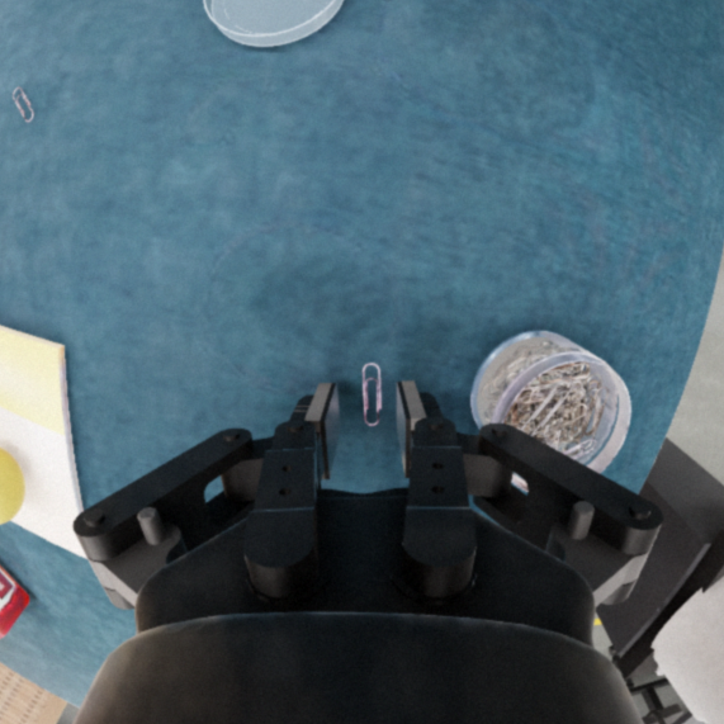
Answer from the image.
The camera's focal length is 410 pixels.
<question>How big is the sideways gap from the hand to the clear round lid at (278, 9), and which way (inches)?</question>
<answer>left: 1.4 in</answer>
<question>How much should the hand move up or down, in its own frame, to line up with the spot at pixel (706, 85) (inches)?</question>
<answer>up: 6.4 in</answer>
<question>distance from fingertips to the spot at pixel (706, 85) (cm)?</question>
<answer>23.9 cm</answer>
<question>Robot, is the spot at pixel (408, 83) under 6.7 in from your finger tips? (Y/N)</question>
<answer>Y</answer>
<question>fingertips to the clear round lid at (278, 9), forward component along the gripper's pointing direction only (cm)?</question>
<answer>1.5 cm</answer>
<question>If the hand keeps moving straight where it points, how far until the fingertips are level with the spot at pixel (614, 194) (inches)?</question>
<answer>0.7 in</answer>
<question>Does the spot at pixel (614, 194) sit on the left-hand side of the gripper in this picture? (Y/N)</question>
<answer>N</answer>
